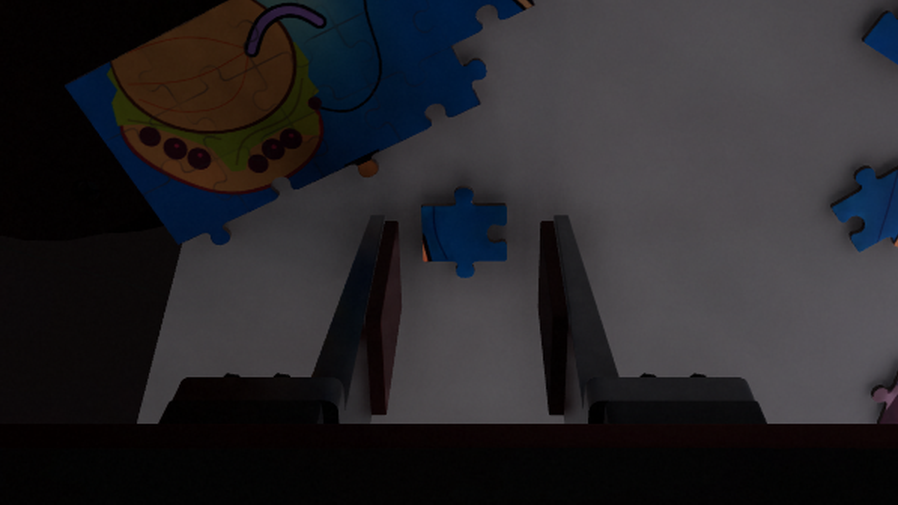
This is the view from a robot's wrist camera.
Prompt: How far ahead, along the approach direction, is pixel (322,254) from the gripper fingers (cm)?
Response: 1.0 cm.

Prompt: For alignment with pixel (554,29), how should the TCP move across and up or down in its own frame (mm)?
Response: Right 19 mm / up 53 mm.

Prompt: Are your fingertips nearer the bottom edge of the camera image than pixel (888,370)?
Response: No.

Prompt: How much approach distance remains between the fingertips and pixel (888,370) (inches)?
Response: 0.4 in.

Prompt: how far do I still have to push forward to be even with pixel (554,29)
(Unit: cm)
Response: 1.0 cm.

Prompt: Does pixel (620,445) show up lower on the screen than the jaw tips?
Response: Yes.

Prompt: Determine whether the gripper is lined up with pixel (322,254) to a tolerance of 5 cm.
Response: Yes.

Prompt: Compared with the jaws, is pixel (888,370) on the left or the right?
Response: Right.

